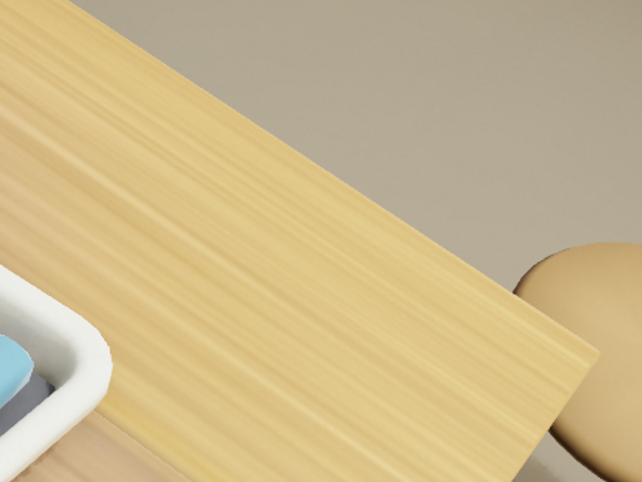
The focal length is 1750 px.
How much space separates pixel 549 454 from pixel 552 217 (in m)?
0.418

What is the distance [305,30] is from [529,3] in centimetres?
41.6

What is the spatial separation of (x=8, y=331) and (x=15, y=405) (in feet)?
0.142

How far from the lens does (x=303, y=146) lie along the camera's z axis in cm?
236.1

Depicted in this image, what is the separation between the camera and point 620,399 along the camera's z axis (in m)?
1.592

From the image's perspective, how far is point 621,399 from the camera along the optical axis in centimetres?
159.3

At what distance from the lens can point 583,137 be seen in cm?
256.2

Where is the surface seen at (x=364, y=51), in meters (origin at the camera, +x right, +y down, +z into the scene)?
(0.063, -0.275, 2.544)

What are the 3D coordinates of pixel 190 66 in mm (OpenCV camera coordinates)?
(-179, -241, 2403)

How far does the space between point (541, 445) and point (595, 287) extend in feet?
1.580

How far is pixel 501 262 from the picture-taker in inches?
91.49

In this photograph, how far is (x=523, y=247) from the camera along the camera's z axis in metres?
2.358

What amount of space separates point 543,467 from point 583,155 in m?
0.595

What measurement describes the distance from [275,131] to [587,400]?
0.888m

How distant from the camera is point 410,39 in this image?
259.8cm

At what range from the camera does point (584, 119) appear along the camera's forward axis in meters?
2.593

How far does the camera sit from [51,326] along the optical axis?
0.891m

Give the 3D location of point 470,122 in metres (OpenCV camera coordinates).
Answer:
(0.211, -0.168, 2.506)
